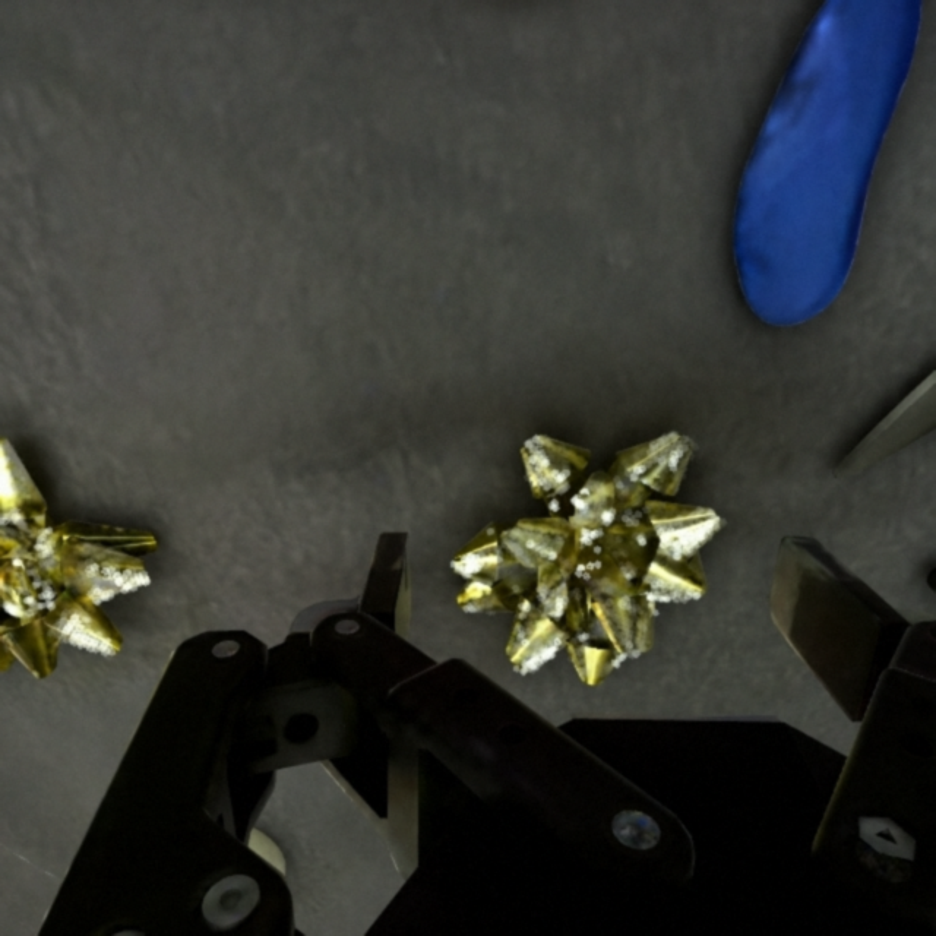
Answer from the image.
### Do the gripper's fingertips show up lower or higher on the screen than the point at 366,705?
higher

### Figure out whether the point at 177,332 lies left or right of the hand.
left

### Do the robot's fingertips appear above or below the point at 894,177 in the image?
below

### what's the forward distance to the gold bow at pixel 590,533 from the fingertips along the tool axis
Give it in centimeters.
0.9 centimetres

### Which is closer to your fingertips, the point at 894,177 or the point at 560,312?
the point at 560,312

